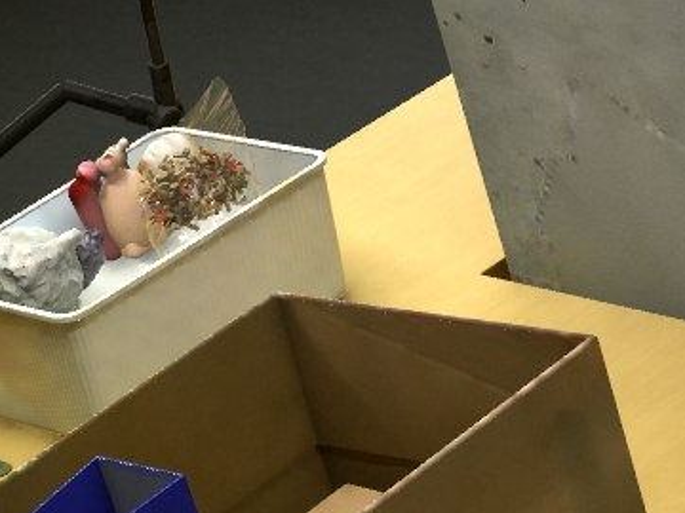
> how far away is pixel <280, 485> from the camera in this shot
approx. 3.08 m
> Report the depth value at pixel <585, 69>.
approx. 3.29 m
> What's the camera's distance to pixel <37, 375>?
approx. 3.46 m
